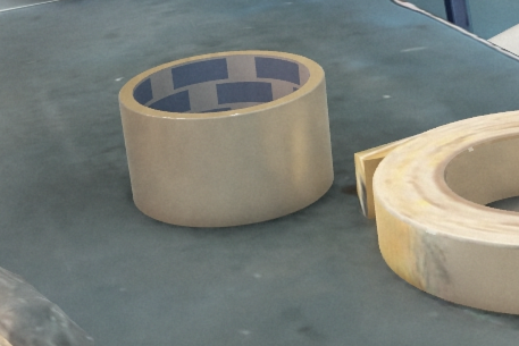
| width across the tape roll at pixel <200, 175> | 8 centimetres |
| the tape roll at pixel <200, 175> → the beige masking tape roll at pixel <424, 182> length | 9 centimetres |
